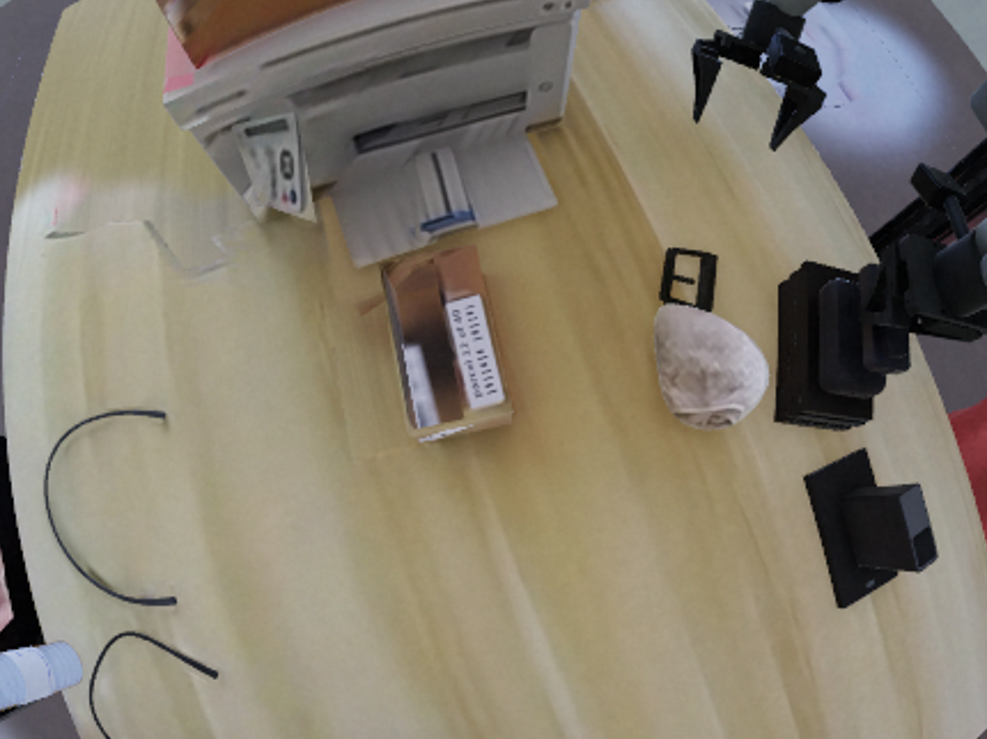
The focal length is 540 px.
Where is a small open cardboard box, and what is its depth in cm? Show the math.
Pixel: (421, 324)
Opposite edges: (426, 252), (462, 433)
Size in the image = √((462 − 426)² + (433 − 252)²) = 185 px
Actual size ≈ 17.1 cm
Distance from the camera = focal length × actual size / size in the image = 540 × 17.1 / 185 = 49.9 cm
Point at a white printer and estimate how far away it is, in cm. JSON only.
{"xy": [453, 47], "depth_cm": 45.7}
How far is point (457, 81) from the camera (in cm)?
50.5
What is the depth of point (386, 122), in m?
0.522
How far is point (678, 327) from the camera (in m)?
0.512
